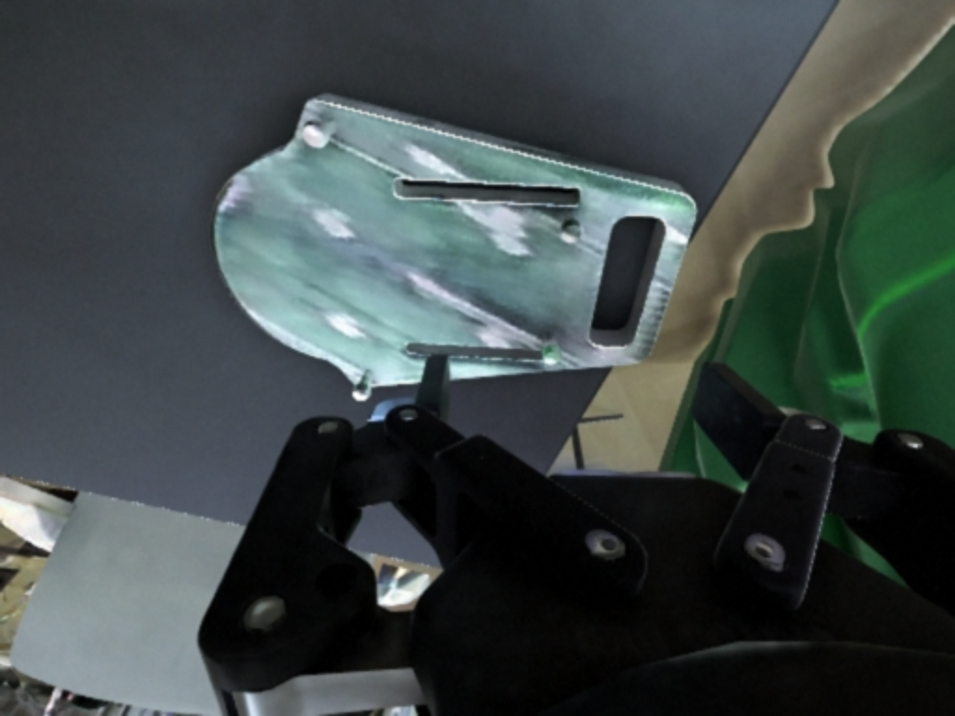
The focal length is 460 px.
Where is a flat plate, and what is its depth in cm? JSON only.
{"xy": [484, 282], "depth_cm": 28.0}
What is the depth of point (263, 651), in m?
0.06
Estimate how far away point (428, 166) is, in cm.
24.0
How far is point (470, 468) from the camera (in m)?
0.09
